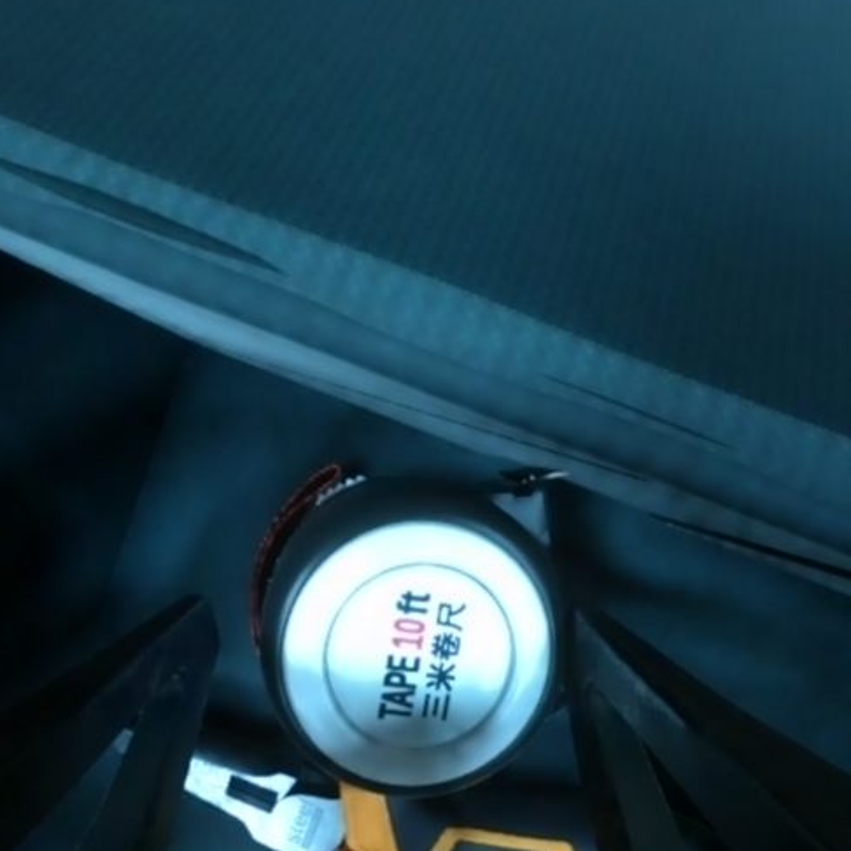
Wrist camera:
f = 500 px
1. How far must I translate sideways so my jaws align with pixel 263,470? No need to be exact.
Left: 1 inch
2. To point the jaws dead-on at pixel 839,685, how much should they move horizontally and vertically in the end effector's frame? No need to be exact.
Right: 4 inches and down: 1 inch
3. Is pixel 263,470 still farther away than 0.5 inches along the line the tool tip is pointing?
Yes
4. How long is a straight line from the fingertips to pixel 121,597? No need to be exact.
~3 inches
